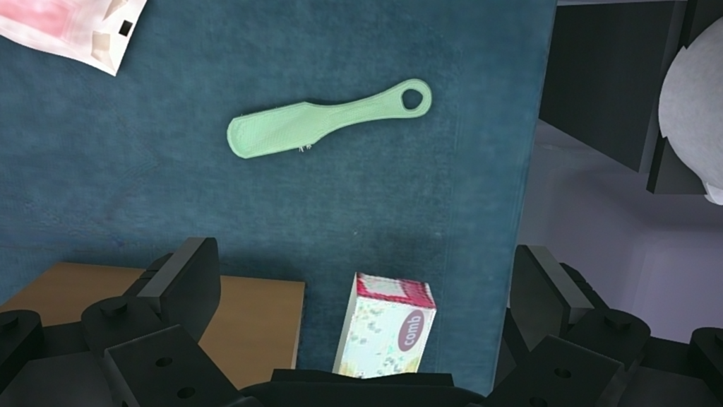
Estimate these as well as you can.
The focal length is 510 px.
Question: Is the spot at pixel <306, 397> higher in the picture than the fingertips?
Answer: no

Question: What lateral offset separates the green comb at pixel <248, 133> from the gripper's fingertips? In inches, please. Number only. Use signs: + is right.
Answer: -3.8

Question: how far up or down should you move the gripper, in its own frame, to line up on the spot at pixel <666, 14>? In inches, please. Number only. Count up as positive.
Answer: 3.1

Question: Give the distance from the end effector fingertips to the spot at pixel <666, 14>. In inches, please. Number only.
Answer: 15.3

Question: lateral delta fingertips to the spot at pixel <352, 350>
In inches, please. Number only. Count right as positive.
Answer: -0.5

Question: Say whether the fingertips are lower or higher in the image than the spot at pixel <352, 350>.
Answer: higher

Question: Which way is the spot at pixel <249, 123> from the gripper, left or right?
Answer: left

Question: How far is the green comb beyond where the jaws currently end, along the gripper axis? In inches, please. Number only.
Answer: 10.1

